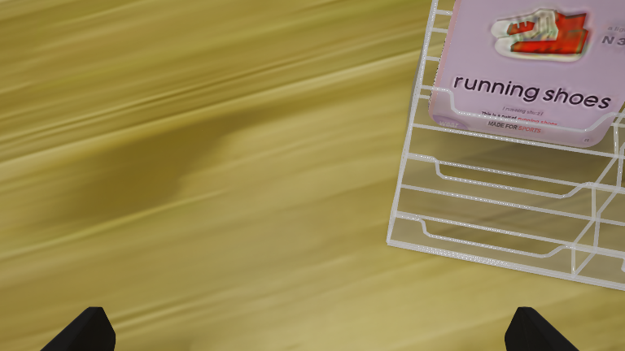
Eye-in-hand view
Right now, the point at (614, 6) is 16.7 cm from the gripper tips.
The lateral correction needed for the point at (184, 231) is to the left.
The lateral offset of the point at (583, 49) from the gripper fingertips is 11.3 cm right.
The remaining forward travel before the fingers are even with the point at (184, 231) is 11.8 cm.
